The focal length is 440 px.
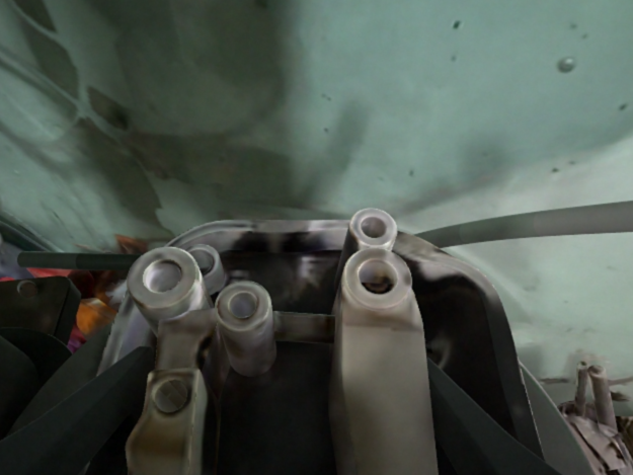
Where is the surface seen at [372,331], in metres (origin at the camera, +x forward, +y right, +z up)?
(0.099, 0.012, -0.021)

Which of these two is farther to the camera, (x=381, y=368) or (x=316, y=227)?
(x=316, y=227)

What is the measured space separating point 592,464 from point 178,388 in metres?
0.58

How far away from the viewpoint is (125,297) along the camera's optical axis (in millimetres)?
123

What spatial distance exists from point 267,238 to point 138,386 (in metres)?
0.06

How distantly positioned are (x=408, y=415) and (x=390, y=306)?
23 mm

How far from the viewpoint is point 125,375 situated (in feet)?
0.29

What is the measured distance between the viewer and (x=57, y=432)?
0.226 ft

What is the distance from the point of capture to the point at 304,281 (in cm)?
14.2

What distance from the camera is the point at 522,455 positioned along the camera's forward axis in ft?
0.23

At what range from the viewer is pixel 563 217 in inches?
5.56

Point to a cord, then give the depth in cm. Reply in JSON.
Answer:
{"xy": [525, 223], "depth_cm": 15.5}

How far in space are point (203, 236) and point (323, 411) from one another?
0.06 meters

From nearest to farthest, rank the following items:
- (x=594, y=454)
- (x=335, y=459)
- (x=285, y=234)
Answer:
(x=335, y=459) < (x=285, y=234) < (x=594, y=454)

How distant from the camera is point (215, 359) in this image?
106 millimetres

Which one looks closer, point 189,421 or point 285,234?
point 189,421

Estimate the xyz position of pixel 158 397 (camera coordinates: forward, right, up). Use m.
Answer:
(0.089, -0.032, -0.032)

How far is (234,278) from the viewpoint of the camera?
14.1 cm
